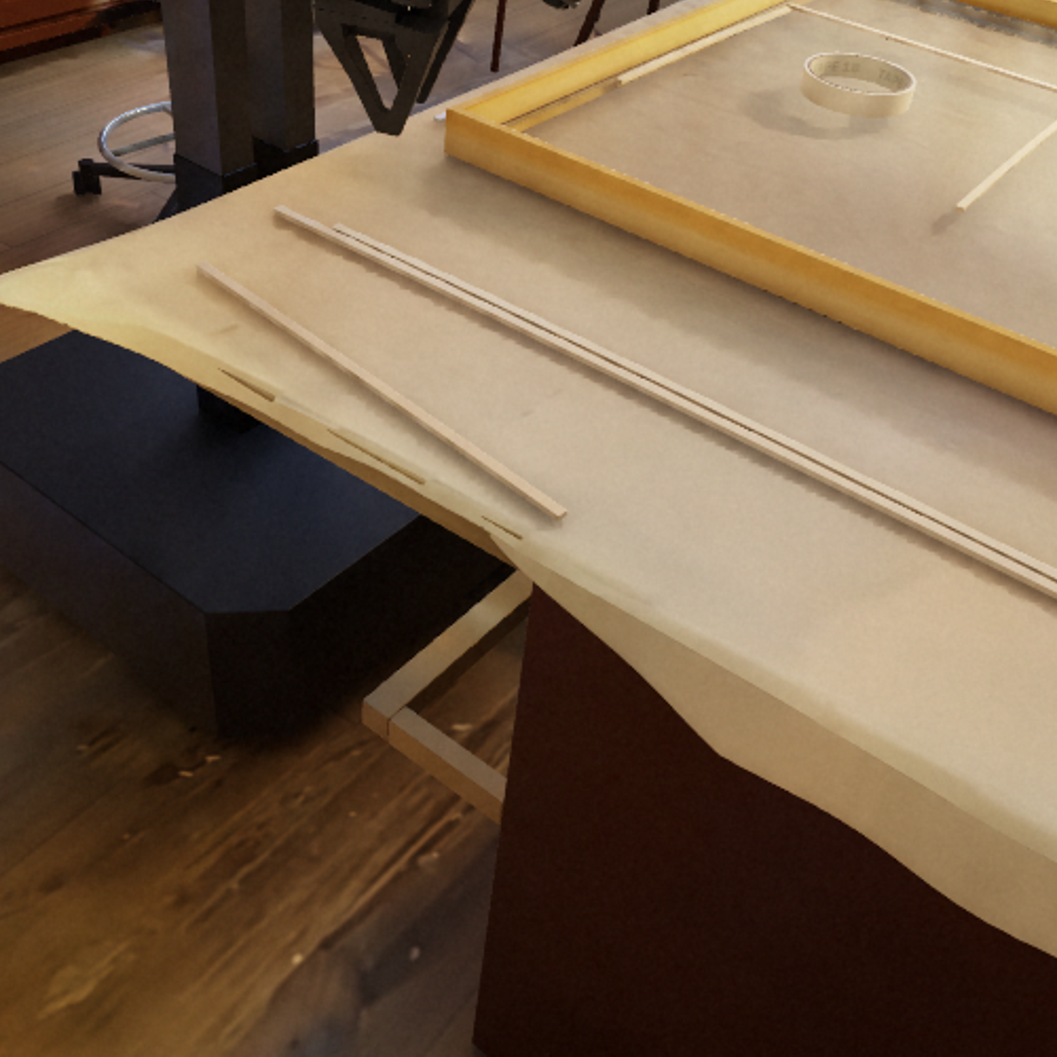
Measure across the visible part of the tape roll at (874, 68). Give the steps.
Actual size ≈ 7.8 cm
Opposite edges: (803, 71), (910, 98)
Size in the image = sqrt((910 - 803)^2 + (98 - 71)^2) = 110 px
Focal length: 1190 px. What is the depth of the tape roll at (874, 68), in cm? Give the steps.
Depth = focal length * actual size / size in the image = 1190 * 7.8 / 110 = 84.4 cm
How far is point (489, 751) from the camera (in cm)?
143.2
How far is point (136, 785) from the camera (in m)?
1.36
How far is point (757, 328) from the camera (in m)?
0.63
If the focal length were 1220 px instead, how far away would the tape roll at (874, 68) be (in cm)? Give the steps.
Depth = focal length * actual size / size in the image = 1220 * 7.8 / 110 = 86.5 cm
